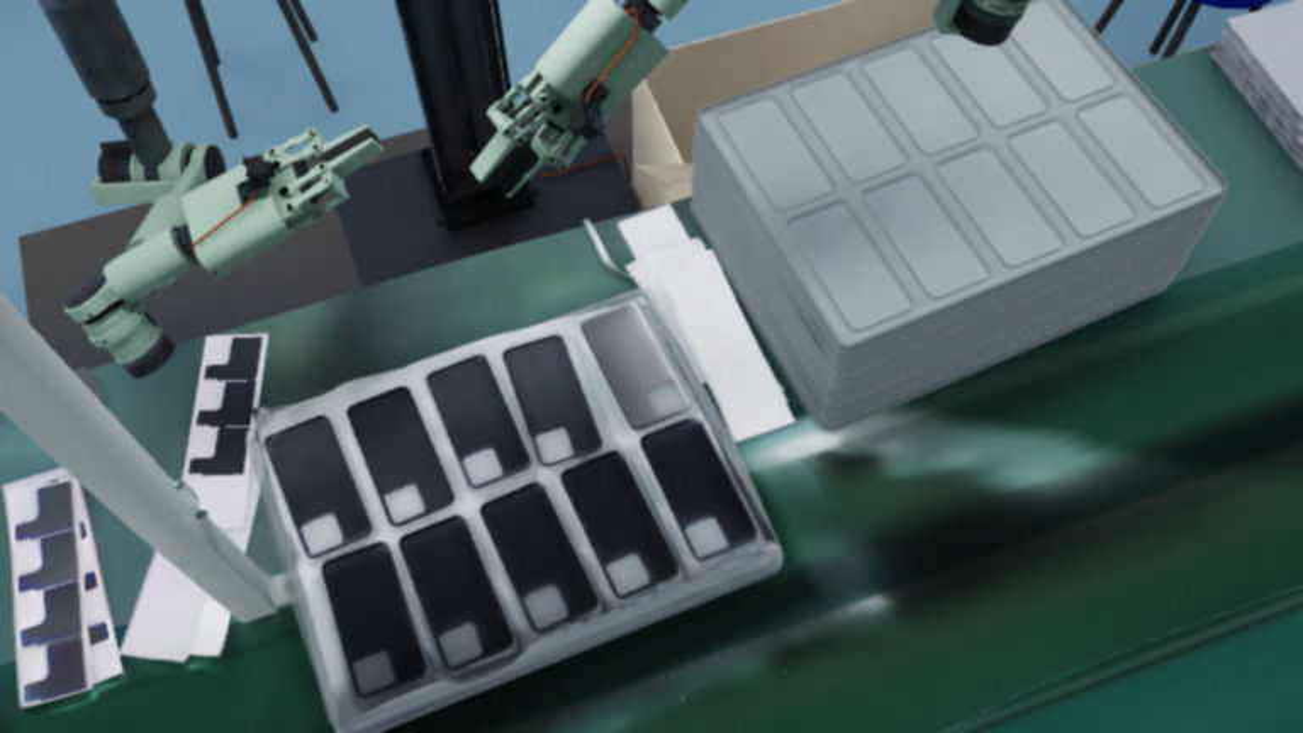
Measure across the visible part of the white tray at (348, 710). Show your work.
Real span ≈ 54.5 cm
Opposite edges: (285, 580), (732, 437)
Span in pixels = √((732 − 285)² + (580 − 437)²) = 469 px
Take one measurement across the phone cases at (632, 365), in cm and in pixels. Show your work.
Real span ≈ 8.2 cm
Opposite edges: (605, 379), (663, 351)
Span in pixels = √((663 − 605)² + (379 − 351)²) = 64 px
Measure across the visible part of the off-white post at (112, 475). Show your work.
Real span ≈ 5.8 cm
Opposite edges: (93, 494), (143, 448)
Span in pixels = √((143 − 93)² + (494 − 448)²) = 68 px
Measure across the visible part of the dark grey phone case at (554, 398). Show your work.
Real span ≈ 7.9 cm
Opposite edges: (521, 410), (581, 389)
Span in pixels = √((581 − 521)² + (410 − 389)²) = 64 px
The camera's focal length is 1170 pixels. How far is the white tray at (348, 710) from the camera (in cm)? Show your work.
Depth = focal length × real span / span in pixels = 1170 × 54.5 / 469 = 136.0 cm
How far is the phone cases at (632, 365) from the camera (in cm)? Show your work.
Depth = focal length × real span / span in pixels = 1170 × 8.2 / 64 = 149.9 cm
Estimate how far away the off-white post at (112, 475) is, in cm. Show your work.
Depth = focal length × real span / span in pixels = 1170 × 5.8 / 68 = 99.8 cm
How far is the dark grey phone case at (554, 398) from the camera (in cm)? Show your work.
Depth = focal length × real span / span in pixels = 1170 × 7.9 / 64 = 144.4 cm
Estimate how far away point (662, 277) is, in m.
1.569
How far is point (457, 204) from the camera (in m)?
2.164
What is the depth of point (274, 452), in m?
1.399
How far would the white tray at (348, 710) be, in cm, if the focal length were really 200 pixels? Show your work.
Depth = focal length × real span / span in pixels = 200 × 54.5 / 469 = 23.2 cm
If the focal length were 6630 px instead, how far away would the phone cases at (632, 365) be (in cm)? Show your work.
Depth = focal length × real span / span in pixels = 6630 × 8.2 / 64 = 849.5 cm
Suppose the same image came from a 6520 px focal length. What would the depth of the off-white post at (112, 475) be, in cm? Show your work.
Depth = focal length × real span / span in pixels = 6520 × 5.8 / 68 = 556.1 cm
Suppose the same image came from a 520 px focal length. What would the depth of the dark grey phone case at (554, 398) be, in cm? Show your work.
Depth = focal length × real span / span in pixels = 520 × 7.9 / 64 = 64.2 cm
